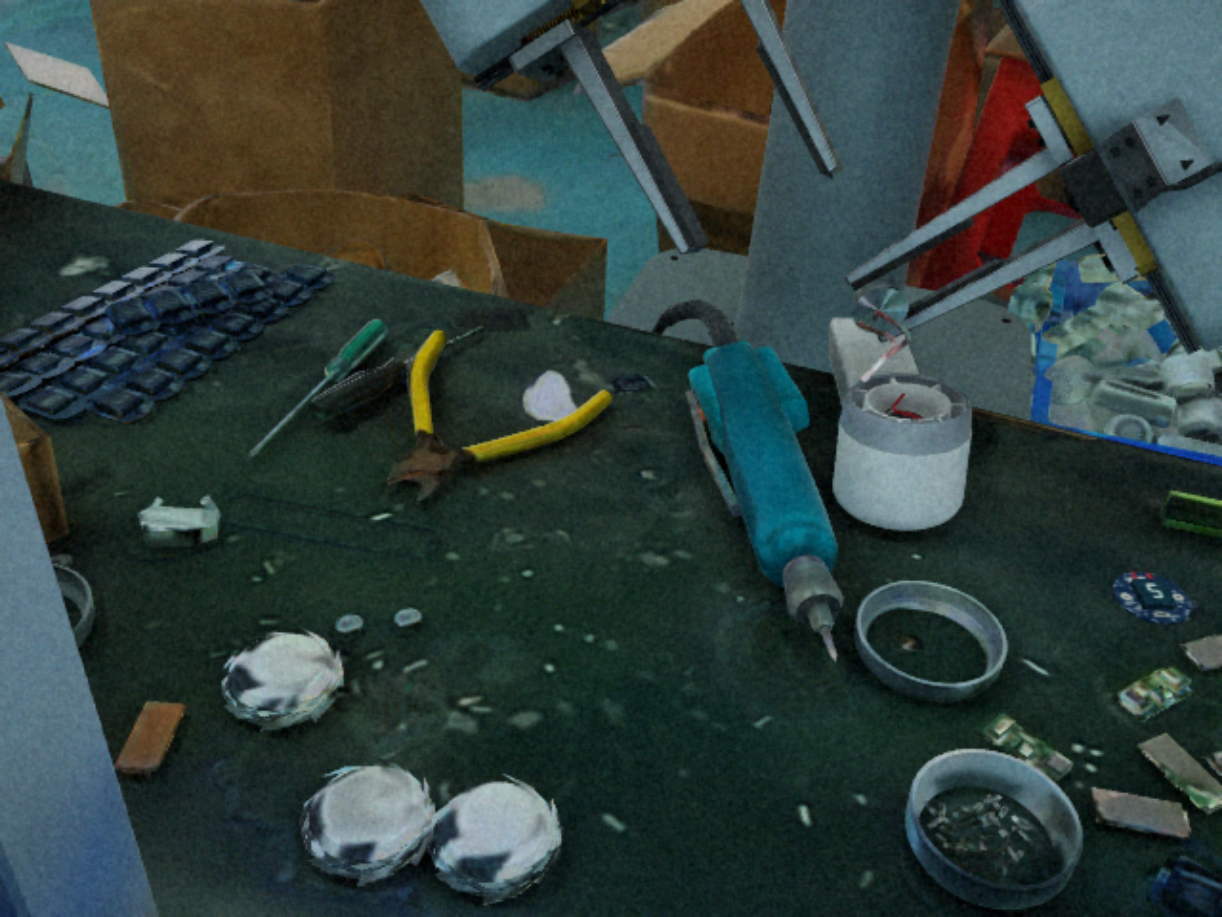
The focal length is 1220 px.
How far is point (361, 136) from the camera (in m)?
1.84
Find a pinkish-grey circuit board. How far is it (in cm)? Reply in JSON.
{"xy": [1106, 801], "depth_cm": 43.1}
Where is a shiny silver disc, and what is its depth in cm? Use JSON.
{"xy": [306, 677], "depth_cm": 44.9}
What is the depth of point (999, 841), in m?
0.42
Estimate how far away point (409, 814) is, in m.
0.40
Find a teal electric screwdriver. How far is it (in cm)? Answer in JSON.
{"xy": [789, 522], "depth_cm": 50.2}
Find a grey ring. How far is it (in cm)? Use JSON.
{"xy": [869, 610], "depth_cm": 50.4}
